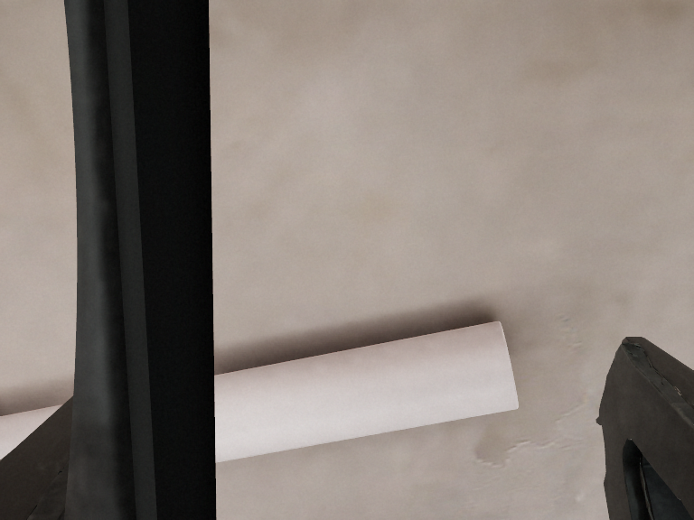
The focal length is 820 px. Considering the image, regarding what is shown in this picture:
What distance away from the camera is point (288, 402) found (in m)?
0.283

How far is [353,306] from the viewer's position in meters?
0.293

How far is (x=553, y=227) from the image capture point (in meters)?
0.274

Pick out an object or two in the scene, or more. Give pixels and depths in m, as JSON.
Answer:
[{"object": "long white pipe", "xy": [332, 400], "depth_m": 0.281}]

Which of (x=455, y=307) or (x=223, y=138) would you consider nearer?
(x=223, y=138)

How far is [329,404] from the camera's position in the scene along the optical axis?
0.923 feet

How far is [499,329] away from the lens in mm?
282

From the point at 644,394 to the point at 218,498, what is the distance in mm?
288

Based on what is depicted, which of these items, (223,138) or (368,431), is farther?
(368,431)

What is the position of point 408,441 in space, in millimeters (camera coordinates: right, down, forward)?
(25, 74, 337)

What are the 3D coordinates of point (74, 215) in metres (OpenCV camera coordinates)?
(-0.088, -0.014, 0.266)

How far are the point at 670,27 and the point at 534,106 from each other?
0.043m

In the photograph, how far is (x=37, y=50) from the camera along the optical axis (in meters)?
0.233

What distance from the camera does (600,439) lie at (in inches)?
13.35

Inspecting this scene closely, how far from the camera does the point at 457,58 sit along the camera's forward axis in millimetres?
237

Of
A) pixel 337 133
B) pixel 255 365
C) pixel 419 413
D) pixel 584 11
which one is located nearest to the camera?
pixel 584 11

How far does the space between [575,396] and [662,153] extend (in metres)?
0.109

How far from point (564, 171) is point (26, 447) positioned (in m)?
0.211
